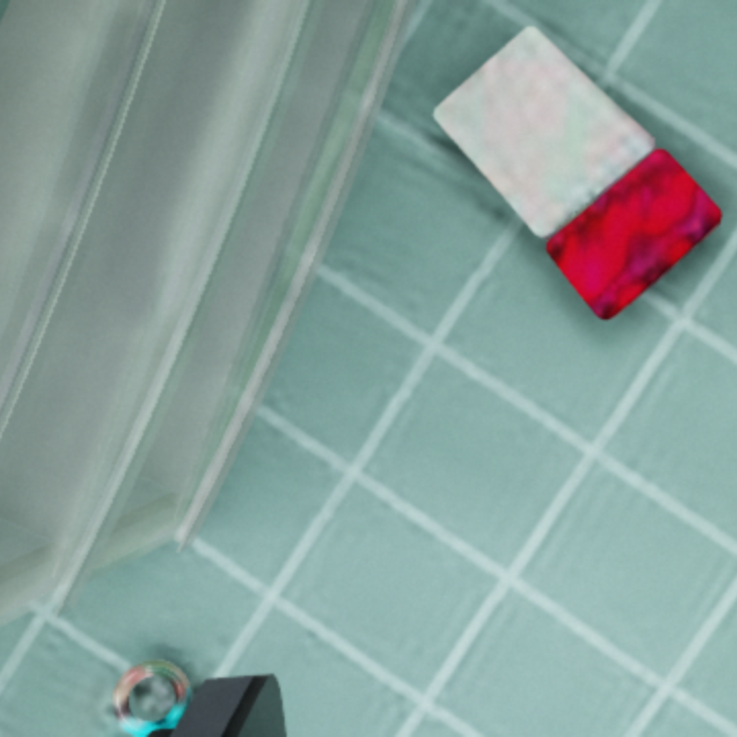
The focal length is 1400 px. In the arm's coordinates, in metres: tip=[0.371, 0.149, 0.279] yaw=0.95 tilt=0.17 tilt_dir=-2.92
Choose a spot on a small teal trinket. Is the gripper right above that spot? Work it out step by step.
Small teal trinket: pixel (136, 725)
Where the gripper would land: (668, 464)
Gap right in the image ~ -0.137 m
Gap up in the image ~ -0.056 m
Image right, in the arm's axes = (cos(yaw), sin(yaw)) = (cos(0.95), sin(0.95)) = (0.582, 0.813)
Image up, in the arm's axes = (-sin(yaw), cos(yaw)) = (-0.813, 0.582)
Move = gap right * image right + gap up * image up = -0.137 * (0.582, 0.813) + (-0.056) * (-0.813, 0.582) = (-0.034, -0.144) m
New position = tip + move = (0.371, 0.149) + (-0.034, -0.144) = (0.337, 0.005) m
Distance to move = sqrt((-0.034)**2 + (-0.144)**2) = 0.148 m
Lined up (within 0.02 m)? 0.148 >= 0.02, so no
